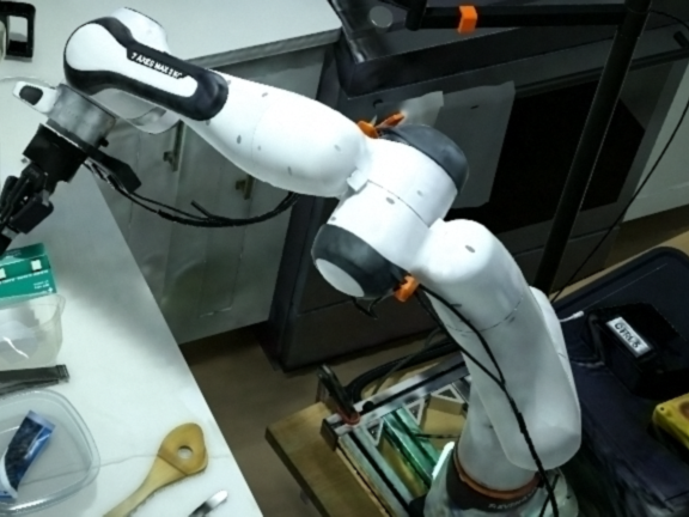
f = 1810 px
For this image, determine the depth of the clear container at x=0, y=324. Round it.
The scene depth at the clear container at x=0, y=324 is 2.3 meters.
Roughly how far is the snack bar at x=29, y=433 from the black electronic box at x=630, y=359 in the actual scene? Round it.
As the crow flies, the snack bar at x=29, y=433 to the black electronic box at x=630, y=359 is 0.8 meters.
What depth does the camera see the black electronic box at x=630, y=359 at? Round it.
From the viewpoint of this photo, the black electronic box at x=630, y=359 is 2.5 meters away.
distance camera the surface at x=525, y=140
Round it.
Seen from the camera, the surface at x=525, y=140 lies at a depth of 3.4 meters.
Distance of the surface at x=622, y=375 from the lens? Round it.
The depth of the surface at x=622, y=375 is 2.5 meters.
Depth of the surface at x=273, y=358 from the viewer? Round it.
Looking through the camera, the surface at x=273, y=358 is about 3.6 meters away.
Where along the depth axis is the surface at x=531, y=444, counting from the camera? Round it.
From where the picture was taken, the surface at x=531, y=444 is about 2.1 meters away.
